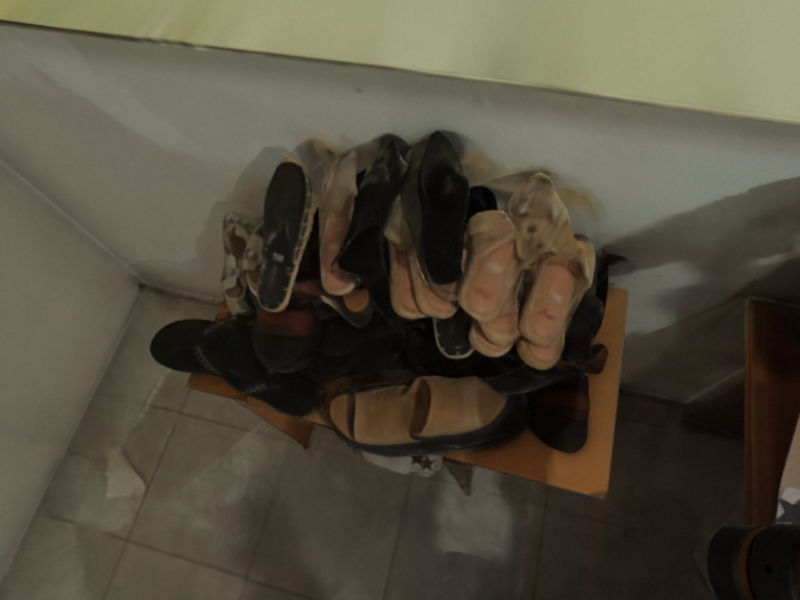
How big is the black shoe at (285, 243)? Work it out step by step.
Real span ≈ 24.4 cm
Edge pixels: (280, 311), (293, 159)
Span in pixels = √((293 - 280)² + (311 - 159)²) = 153 px
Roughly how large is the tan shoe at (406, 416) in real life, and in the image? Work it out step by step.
Real span ≈ 33.8 cm
Edge pixels: (332, 425), (525, 404)
Span in pixels = √((525 - 332)² + (425 - 404)²) = 194 px
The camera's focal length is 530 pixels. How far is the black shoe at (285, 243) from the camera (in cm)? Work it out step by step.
Distance = focal length × real span / span in pixels = 530 × 24.4 / 153 = 84.5 cm
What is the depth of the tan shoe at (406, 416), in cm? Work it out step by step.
Distance = focal length × real span / span in pixels = 530 × 33.8 / 194 = 92.3 cm
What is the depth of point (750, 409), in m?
0.913
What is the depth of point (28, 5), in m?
0.359
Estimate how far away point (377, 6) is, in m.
0.327
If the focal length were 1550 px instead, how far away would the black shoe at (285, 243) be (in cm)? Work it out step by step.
Distance = focal length × real span / span in pixels = 1550 × 24.4 / 153 = 247.2 cm
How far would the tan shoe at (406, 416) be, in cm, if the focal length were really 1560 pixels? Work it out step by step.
Distance = focal length × real span / span in pixels = 1560 × 33.8 / 194 = 271.8 cm
